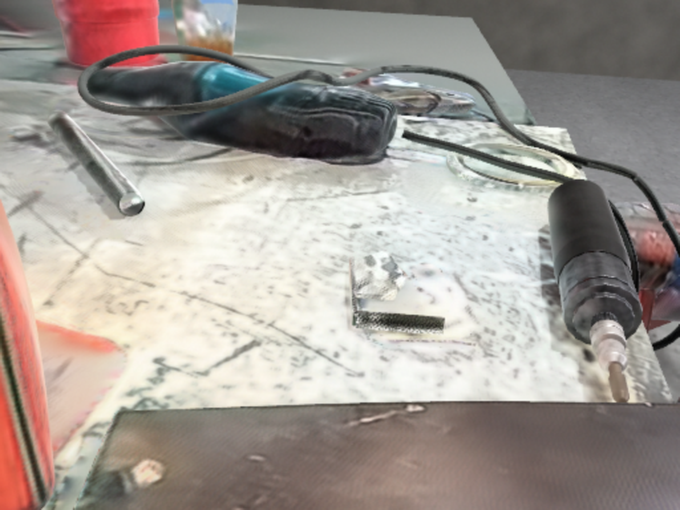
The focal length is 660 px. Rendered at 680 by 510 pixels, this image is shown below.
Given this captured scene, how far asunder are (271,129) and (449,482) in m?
0.462

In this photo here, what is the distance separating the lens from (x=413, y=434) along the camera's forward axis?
27.1 centimetres

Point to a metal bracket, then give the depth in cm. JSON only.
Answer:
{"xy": [379, 272], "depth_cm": 44.2}

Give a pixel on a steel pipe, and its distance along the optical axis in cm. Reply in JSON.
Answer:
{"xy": [121, 191], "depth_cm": 50.7}

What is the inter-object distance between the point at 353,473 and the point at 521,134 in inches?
20.94

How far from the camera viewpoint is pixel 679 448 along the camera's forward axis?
0.265 meters

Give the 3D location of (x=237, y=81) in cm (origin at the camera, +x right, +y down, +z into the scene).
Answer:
(-10.5, -17.6, 66.9)

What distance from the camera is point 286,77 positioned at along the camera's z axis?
60.7 centimetres

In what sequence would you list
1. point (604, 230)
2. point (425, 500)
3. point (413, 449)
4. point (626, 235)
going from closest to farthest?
point (425, 500), point (413, 449), point (604, 230), point (626, 235)

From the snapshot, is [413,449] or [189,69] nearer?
[413,449]

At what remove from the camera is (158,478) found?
25.7 cm

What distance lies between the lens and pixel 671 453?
0.263 m

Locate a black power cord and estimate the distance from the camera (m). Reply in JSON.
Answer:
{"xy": [482, 154], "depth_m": 0.620}

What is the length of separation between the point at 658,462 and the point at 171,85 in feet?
1.866

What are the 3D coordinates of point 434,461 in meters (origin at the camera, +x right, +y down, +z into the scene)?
(0.037, 0.081, 0.258)

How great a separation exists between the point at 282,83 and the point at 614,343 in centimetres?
39.0

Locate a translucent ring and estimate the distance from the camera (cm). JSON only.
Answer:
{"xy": [460, 171], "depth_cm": 60.7}

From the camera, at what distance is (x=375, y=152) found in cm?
63.9

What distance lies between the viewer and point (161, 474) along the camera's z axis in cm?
25.8

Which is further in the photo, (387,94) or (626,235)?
(387,94)

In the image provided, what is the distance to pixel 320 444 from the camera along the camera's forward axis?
268 mm
